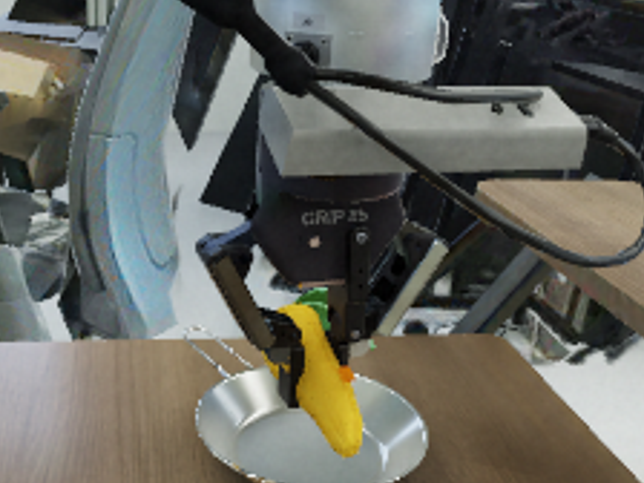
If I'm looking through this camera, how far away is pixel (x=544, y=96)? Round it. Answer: Approx. 0.38 meters.
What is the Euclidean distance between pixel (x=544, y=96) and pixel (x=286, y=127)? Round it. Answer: Approx. 0.13 meters.
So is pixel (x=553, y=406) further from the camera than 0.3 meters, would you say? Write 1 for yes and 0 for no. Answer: 1
